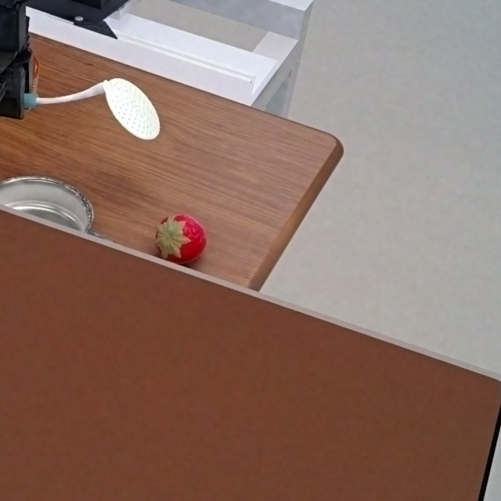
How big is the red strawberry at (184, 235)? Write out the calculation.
Real span ≈ 4.0 cm
Edge pixels: (159, 252), (200, 225)
Span in the image = √((200 - 159)² + (252 - 225)²) = 49 px
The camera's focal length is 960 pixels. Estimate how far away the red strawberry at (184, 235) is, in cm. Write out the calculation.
Depth = focal length · real span / span in the image = 960 · 4.0 / 49 = 78.4 cm
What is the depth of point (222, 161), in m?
0.91
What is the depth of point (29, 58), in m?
0.77
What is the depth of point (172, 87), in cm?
100.0
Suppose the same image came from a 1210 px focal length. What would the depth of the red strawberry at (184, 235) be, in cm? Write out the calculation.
Depth = focal length · real span / span in the image = 1210 · 4.0 / 49 = 98.8 cm
